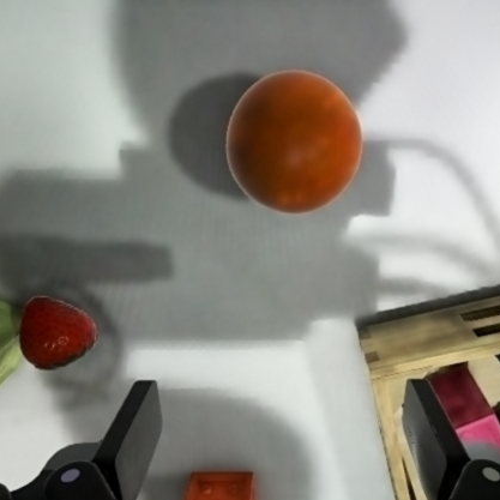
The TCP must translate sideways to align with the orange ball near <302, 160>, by 0.3in right.
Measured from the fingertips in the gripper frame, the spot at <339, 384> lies 1.7in right, 4.0in down and 5.4in forward.
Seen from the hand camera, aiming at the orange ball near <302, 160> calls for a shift up.
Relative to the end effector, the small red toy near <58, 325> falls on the left.
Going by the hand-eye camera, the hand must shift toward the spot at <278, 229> up.
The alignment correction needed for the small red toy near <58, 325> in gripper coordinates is 5.7in left and 1.2in down.
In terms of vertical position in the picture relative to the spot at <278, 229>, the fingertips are further down.
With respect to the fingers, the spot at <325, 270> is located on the right.
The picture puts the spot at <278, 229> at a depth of 10.7in.
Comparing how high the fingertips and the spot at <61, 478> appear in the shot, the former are higher.
